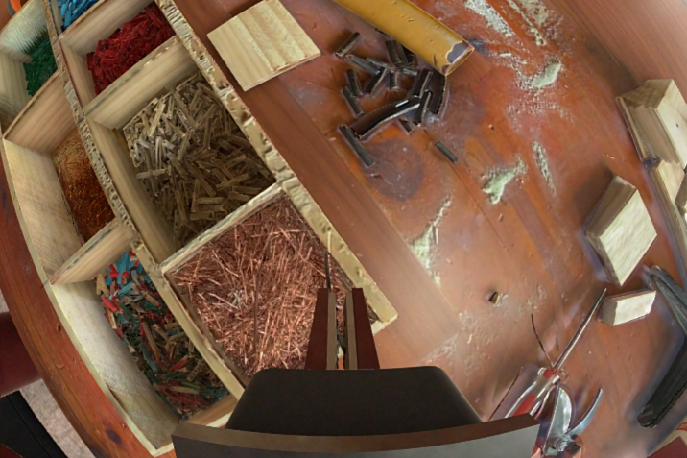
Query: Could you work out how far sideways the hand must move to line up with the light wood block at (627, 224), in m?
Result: 0.21 to the right
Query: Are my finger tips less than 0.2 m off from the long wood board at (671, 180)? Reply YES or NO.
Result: NO
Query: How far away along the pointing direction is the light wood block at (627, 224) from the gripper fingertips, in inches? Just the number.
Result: 3
